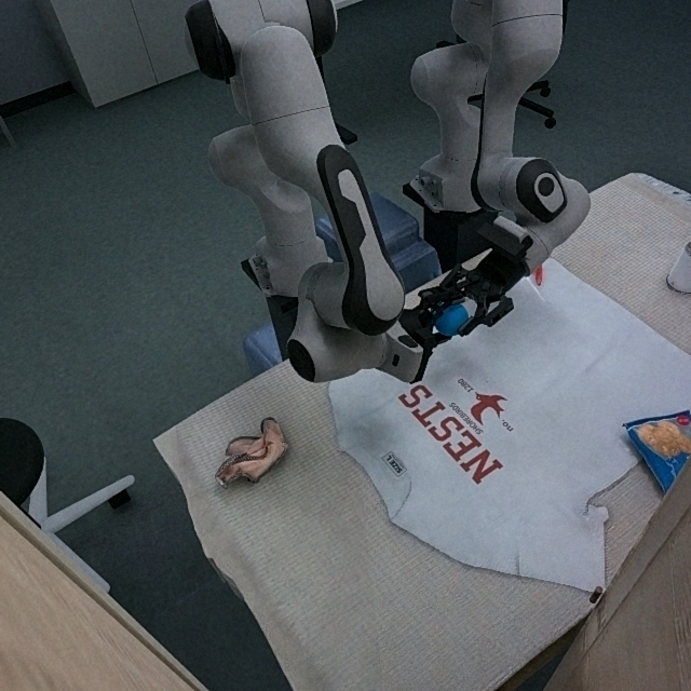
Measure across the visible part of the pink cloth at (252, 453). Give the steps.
Physical span ≈ 15.2 cm
Edges: (219, 484), (279, 429)
Apparent span = sqrt((279 - 219)^2 + (484 - 429)^2) = 81 px
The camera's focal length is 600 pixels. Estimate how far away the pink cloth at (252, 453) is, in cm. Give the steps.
Depth = focal length * physical span / apparent span = 600 * 15.2 / 81 = 112.6 cm
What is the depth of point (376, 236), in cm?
81.0
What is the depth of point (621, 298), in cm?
130.1
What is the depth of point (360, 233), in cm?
79.3
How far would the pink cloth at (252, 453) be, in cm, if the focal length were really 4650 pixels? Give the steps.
Depth = focal length * physical span / apparent span = 4650 * 15.2 / 81 = 872.6 cm
